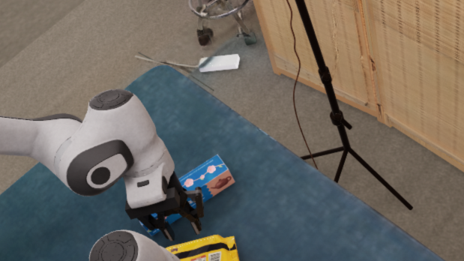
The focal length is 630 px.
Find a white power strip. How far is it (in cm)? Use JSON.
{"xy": [212, 61], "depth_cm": 266.2}
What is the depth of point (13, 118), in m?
1.018
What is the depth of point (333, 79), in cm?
231.5
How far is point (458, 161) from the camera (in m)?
2.113
